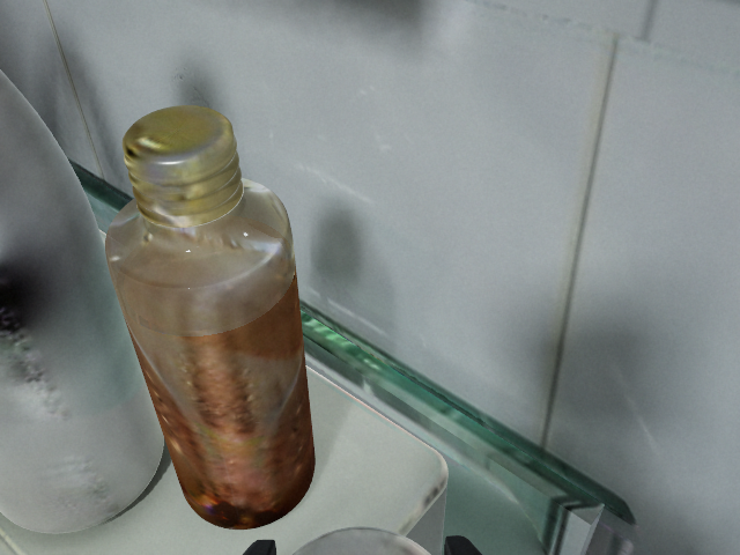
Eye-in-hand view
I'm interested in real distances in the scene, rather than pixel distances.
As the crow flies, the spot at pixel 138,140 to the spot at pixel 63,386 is 7.9 centimeters.
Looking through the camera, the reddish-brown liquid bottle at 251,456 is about 22.2 centimeters away.
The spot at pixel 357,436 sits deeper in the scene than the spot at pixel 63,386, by 6.9 centimeters.
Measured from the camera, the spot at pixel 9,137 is 17.4 centimeters away.
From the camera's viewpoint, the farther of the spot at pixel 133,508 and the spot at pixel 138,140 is the spot at pixel 133,508.
